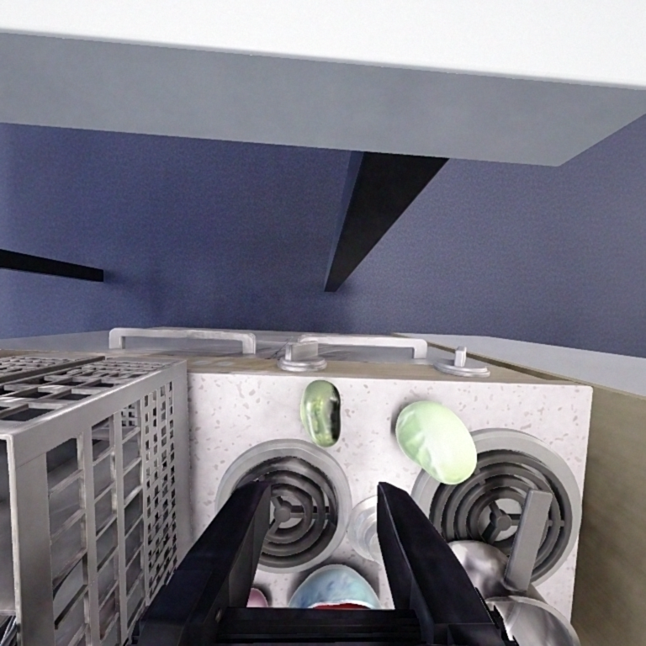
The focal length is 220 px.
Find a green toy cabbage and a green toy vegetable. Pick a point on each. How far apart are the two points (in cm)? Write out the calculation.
Green toy cabbage: pixel (448, 460), depth ≈ 14.6 cm
Green toy vegetable: pixel (320, 400), depth ≈ 16.5 cm
Difference across the image ≈ 9.1 cm
Depth difference = 16.5 - 14.6 = 1.9 cm
Distance = √(difference across the image² + depth difference²) = √(9.1² + 1.9²) = 9.3 cm
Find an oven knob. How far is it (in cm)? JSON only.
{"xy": [477, 368], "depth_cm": 24.3}
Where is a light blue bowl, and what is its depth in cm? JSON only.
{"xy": [335, 588], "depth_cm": 17.5}
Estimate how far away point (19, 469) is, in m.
0.08
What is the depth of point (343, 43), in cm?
4.5
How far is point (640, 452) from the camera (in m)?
0.17
